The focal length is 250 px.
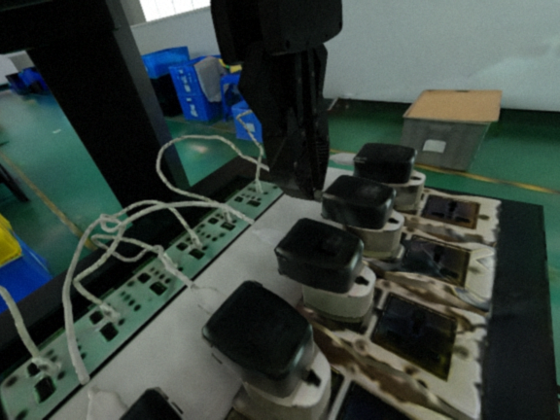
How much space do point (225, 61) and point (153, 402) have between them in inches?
7.82

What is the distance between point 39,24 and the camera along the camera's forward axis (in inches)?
13.04

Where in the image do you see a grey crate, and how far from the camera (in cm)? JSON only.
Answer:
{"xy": [432, 150], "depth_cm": 167.0}

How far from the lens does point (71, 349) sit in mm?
126

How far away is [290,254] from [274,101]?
10.4 cm

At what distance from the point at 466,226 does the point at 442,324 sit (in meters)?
0.108

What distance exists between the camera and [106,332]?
7.76 inches

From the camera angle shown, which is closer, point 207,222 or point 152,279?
point 152,279

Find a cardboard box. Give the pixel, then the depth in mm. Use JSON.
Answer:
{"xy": [463, 100], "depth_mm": 1709}

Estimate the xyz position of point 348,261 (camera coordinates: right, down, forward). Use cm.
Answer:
(3.9, 3.1, 15.9)

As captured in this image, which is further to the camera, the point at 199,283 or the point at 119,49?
the point at 119,49

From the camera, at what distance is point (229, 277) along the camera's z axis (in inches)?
8.95

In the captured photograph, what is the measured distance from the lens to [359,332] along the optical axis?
6.88 inches

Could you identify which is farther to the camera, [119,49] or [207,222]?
[119,49]

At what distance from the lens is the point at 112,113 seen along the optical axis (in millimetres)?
457

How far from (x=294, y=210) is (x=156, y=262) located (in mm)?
164

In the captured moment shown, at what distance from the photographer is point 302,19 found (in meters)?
0.152

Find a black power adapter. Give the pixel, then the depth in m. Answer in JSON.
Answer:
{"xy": [305, 260], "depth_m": 0.163}

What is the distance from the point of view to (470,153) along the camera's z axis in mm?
1574

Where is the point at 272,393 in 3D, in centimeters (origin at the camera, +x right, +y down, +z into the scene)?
(-0.5, 8.8, 12.2)
